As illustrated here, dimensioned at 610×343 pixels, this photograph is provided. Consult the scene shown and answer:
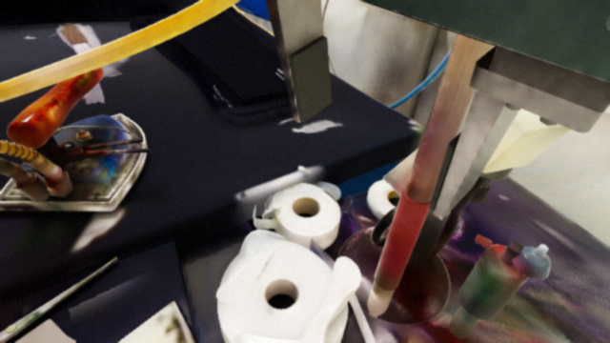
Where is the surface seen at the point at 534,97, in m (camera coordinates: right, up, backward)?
(0.050, 0.016, -0.073)

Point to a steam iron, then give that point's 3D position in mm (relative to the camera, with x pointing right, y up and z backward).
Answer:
(104, 151), at (-242, 24, -402)

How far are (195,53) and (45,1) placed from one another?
552 millimetres

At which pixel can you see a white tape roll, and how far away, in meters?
[279, 208], 0.430 meters

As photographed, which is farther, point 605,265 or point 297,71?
point 605,265

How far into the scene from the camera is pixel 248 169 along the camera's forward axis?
1.555 ft

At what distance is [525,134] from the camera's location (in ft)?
0.877

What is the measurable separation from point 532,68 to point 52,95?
449 mm

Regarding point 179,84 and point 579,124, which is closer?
point 579,124

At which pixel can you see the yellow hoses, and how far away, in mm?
[133, 41], 174 mm

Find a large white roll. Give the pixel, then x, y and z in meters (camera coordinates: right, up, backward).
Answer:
[270, 258], at (-0.039, -0.098, -0.373)

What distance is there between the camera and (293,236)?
0.406 metres

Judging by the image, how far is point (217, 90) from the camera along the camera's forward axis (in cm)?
61.7

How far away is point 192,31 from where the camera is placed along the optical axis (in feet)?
2.748

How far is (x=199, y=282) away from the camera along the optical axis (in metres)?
0.377

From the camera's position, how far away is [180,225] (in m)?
0.392

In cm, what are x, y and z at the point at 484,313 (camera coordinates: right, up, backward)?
(16.1, -12.8, -29.8)

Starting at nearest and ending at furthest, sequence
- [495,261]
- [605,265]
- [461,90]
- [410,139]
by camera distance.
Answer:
[461,90], [495,261], [605,265], [410,139]

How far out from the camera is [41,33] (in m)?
0.853

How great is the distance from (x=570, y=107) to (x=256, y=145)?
0.472 meters

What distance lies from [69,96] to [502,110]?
447mm
